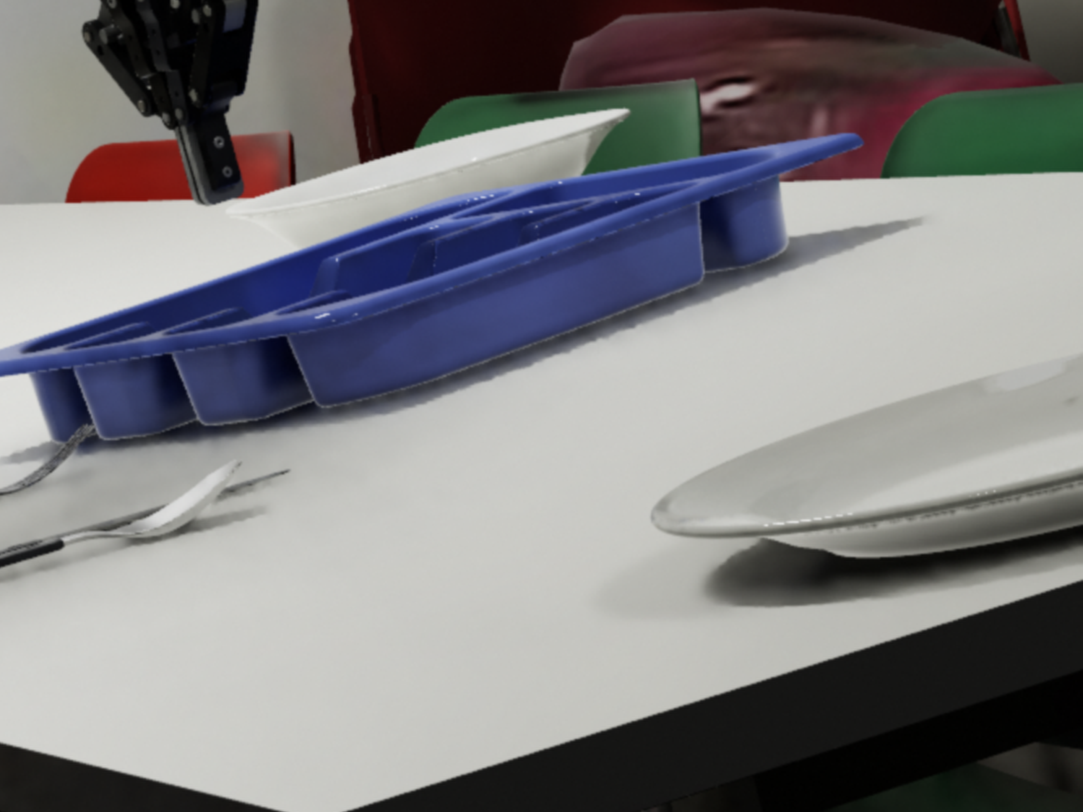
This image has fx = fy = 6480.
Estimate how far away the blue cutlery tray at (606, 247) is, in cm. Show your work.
Actual size ≈ 38.6 cm
Opposite edges: (45, 422), (860, 146)
Apparent size = sqrt((860 - 45)^2 + (422 - 146)^2) = 860 px
Distance = focal length * actual size / apparent size = 6480 * 38.6 / 860 = 290.8 cm
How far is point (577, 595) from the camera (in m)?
2.060
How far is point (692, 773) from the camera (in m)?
1.805
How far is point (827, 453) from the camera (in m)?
2.094
